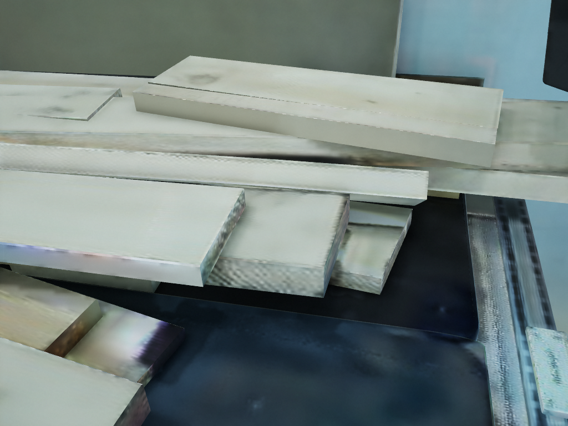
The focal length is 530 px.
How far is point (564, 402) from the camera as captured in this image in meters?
0.233

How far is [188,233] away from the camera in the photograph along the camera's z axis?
23.9cm

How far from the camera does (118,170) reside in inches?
11.73

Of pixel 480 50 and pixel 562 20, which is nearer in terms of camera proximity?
pixel 562 20

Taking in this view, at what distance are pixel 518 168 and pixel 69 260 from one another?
26.0 centimetres

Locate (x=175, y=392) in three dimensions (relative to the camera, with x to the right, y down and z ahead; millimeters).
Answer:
(-49, 81, 237)

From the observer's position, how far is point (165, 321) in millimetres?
274

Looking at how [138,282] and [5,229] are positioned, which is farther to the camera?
[138,282]

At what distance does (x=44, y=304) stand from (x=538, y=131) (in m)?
0.297

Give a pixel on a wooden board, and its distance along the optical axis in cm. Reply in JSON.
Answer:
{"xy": [357, 86], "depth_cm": 36.0}

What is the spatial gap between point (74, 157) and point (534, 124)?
0.280 meters

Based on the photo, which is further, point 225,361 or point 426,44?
point 426,44

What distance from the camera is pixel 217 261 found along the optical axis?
24.3 cm

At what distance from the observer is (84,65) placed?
858mm

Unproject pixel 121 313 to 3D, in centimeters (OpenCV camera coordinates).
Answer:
(-8.3, 5.1, 26.9)

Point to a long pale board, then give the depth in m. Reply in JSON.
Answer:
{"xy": [55, 100], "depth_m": 0.398}

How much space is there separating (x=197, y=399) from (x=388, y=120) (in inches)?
7.39

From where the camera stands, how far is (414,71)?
0.731 meters

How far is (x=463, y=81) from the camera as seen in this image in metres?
0.639
